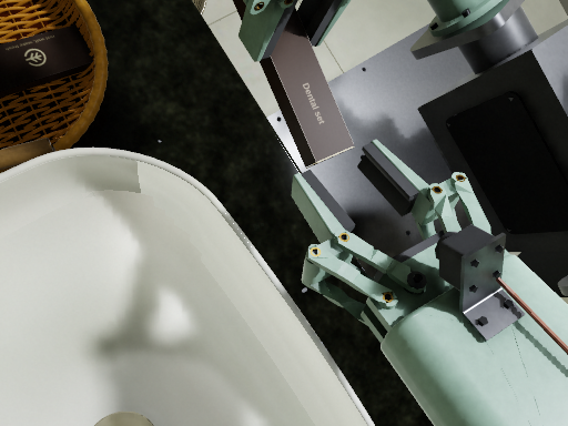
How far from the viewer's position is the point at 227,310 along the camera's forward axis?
1.416ft

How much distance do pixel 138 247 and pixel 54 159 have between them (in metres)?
0.12

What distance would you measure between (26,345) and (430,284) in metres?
0.32

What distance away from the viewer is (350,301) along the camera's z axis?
10.97 inches

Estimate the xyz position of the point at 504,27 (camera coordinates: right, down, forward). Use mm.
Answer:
(283, -239, 612)

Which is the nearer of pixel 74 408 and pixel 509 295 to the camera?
pixel 509 295

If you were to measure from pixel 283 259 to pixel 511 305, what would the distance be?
28.8 centimetres

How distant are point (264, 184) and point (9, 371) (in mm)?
281

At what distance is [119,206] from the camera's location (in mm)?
395

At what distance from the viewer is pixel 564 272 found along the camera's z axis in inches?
51.64

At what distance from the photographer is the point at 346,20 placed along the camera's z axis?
1437 millimetres

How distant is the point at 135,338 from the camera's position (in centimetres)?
41.9

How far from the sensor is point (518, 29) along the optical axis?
0.62 meters

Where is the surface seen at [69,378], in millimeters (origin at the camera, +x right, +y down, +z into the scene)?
(-180, 139, 400)

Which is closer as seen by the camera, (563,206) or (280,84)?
(280,84)

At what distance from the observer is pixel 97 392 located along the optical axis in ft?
1.33

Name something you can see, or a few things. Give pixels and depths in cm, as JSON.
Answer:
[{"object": "dark brown box", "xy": [297, 90], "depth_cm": 31.0}]

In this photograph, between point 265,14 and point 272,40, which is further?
point 272,40
